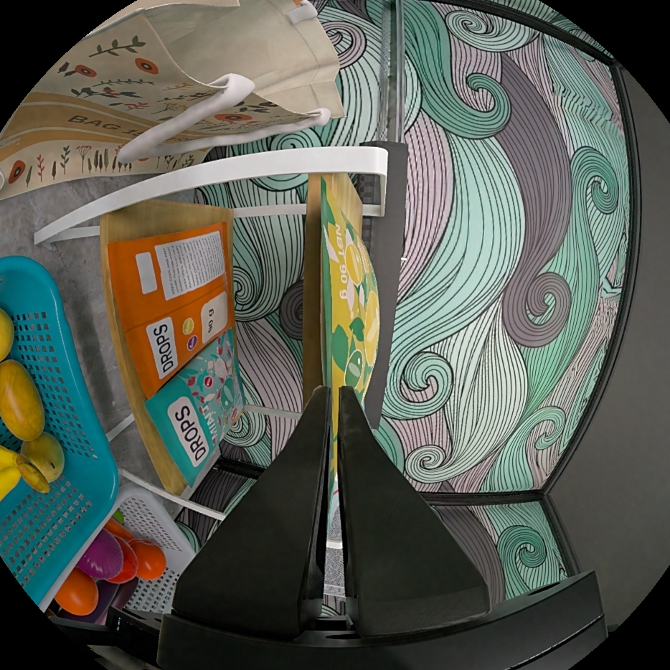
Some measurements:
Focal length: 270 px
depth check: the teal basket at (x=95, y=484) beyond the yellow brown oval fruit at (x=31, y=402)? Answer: Yes
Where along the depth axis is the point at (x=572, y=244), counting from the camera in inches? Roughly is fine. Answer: 15
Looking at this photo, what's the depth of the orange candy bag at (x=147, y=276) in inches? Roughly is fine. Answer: 7
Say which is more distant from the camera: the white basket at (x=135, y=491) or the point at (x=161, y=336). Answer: white basket at (x=135, y=491)
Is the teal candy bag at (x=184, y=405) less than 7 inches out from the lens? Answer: No
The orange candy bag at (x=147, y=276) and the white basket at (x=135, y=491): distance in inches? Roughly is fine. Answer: 10
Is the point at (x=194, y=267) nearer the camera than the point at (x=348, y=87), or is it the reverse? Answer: point at (x=194, y=267)
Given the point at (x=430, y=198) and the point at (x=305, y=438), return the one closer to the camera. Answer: point at (x=305, y=438)
